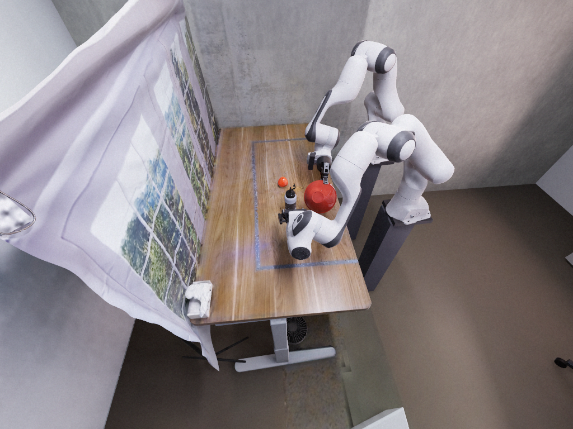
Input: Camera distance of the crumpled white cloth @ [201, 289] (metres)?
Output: 0.97 metres
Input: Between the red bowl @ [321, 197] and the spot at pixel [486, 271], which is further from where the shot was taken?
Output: the spot at pixel [486, 271]
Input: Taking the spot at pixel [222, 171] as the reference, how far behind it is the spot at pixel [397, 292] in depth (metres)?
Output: 0.35 metres
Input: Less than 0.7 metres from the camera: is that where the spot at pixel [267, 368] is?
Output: no
